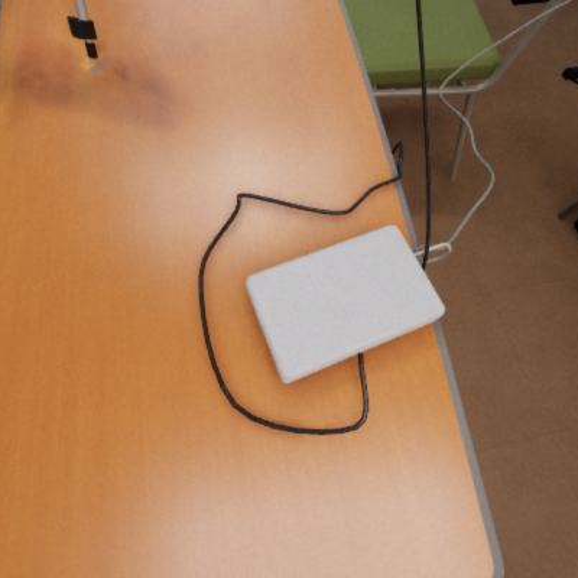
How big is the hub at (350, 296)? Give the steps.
True size ≈ 14.7 cm
Endpoints: (263, 331), (421, 268)
Size in the image = sqrt((421 - 263)^2 + (331 - 268)^2) = 170 px
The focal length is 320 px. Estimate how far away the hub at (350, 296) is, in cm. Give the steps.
Depth = focal length * true size / size in the image = 320 * 14.7 / 170 = 27.7 cm
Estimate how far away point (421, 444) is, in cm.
25.4
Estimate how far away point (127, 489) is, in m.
0.238
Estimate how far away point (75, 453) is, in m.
0.245
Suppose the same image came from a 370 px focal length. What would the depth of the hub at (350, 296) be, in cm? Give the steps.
Depth = focal length * true size / size in the image = 370 * 14.7 / 170 = 32.0 cm
